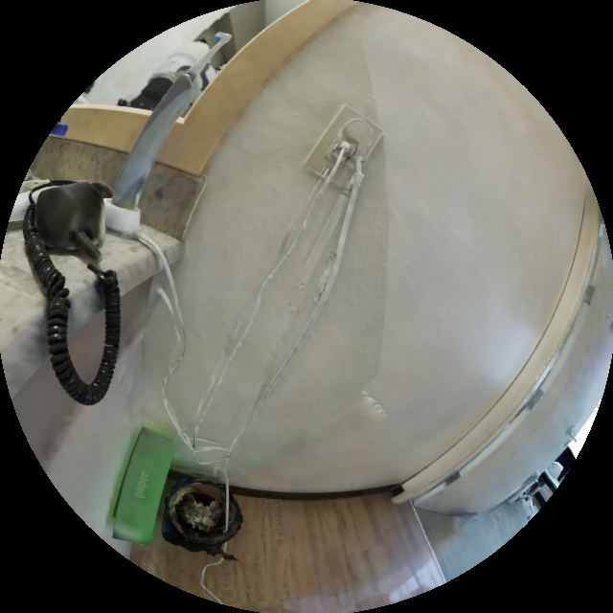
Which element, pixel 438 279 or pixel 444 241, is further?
pixel 438 279

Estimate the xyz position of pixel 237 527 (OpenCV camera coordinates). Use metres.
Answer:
(-0.190, 0.603, 0.334)

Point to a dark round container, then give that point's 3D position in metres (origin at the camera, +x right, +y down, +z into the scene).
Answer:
(189, 496), at (-0.379, 0.614, 0.417)

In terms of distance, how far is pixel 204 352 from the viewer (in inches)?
12.15

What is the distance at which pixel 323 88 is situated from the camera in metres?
0.18

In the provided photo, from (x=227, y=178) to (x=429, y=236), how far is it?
0.987 feet

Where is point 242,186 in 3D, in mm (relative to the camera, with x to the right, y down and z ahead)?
(-77, -146, 223)

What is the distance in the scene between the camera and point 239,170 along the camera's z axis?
21.4 cm

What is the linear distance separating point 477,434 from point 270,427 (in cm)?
99.5

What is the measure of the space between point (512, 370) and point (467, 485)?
0.78 m

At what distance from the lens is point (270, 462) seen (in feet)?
1.58

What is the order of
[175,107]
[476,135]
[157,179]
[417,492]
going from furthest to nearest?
[417,492]
[476,135]
[157,179]
[175,107]

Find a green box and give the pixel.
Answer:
(141, 469)

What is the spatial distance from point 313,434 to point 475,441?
2.912 feet

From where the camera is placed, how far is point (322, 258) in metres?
0.28

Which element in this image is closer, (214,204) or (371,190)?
(214,204)

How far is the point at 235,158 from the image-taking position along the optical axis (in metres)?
0.21

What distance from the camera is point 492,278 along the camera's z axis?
342 mm

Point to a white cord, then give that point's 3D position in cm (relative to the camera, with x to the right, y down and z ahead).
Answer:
(346,148), at (4.4, -17.2, 18.7)

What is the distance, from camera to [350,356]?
35.3 centimetres
